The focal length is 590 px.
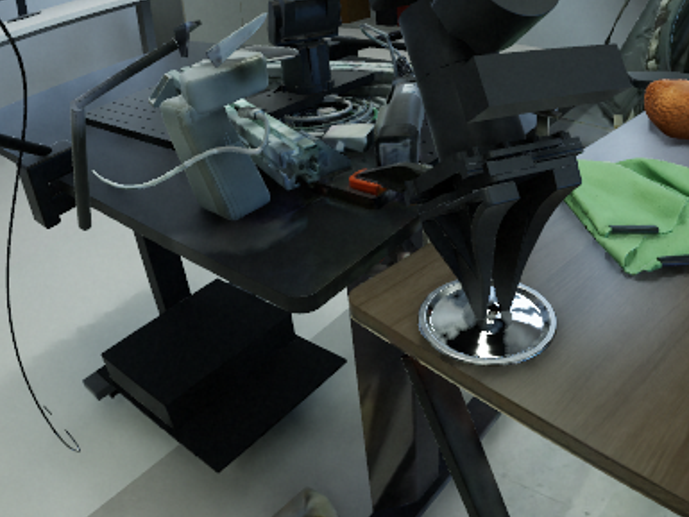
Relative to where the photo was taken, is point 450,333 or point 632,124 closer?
point 450,333

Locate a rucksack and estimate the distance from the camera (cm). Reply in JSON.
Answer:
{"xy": [680, 11], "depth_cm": 113.0}

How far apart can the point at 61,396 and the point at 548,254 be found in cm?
130.3

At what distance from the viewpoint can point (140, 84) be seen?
3.426 feet

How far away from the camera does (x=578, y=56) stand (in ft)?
0.868

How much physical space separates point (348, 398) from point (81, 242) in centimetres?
125.8

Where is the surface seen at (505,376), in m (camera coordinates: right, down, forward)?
(0.102, 0.076, 0.358)

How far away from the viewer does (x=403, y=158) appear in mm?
554

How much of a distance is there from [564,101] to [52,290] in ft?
6.022

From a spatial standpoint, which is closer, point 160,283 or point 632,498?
point 632,498

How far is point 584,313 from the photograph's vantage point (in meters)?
0.399

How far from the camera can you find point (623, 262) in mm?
430

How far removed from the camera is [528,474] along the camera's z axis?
107.3 cm

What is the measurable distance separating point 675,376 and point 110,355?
1.143 metres

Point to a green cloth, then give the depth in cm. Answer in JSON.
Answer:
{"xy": [675, 217], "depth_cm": 48.0}

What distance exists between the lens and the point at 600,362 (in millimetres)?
357

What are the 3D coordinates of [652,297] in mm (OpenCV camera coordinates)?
(234, 32, 404)

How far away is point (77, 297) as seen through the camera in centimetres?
171.4
